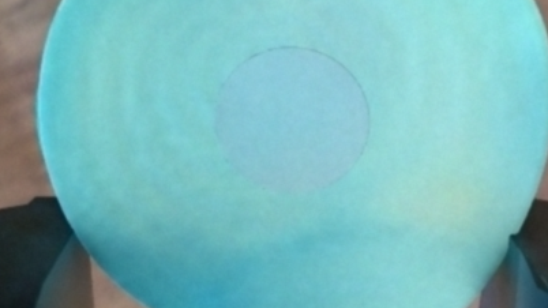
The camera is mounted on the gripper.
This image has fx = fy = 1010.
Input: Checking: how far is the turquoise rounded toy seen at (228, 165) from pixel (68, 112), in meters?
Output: 0.019 m
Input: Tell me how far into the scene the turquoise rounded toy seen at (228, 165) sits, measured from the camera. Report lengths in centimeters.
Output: 11.9 cm
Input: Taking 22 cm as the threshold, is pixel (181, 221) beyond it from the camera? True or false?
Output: false
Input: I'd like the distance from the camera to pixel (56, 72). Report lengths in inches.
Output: 4.6 in
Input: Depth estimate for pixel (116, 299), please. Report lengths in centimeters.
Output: 20.7 cm
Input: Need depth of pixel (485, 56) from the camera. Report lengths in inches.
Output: 4.4 in
